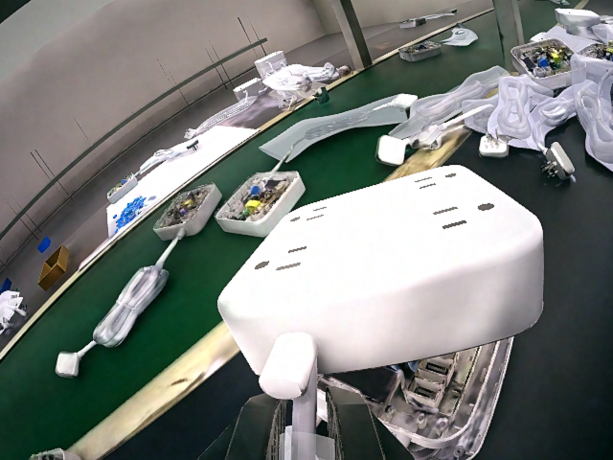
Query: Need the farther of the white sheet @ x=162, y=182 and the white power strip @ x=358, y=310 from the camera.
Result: white sheet
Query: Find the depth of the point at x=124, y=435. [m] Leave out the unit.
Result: 0.220
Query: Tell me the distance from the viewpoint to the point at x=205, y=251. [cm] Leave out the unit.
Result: 40.7
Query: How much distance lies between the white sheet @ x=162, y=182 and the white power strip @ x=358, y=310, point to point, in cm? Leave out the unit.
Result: 74.7
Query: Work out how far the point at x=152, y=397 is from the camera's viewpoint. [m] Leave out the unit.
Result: 0.246
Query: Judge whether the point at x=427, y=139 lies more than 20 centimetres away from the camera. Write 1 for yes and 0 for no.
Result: 1
